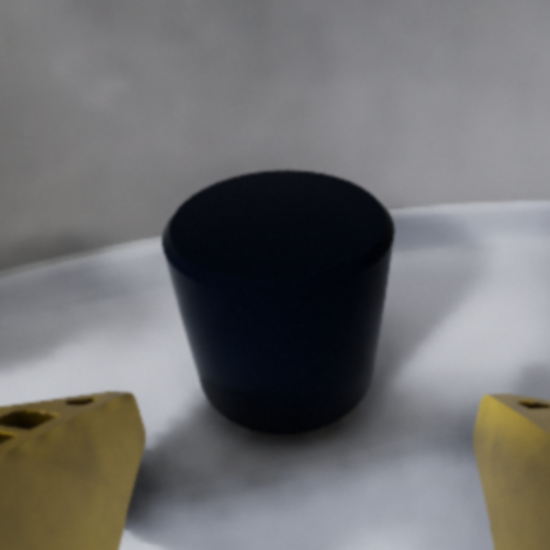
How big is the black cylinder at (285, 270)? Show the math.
Real size ≈ 6.7 cm
Opposite edges: (261, 171), (325, 426)
Size in pixels = √((325 − 261)² + (426 − 171)²) = 263 px
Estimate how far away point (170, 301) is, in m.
0.146
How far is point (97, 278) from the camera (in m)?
0.142
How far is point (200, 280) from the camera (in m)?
0.076
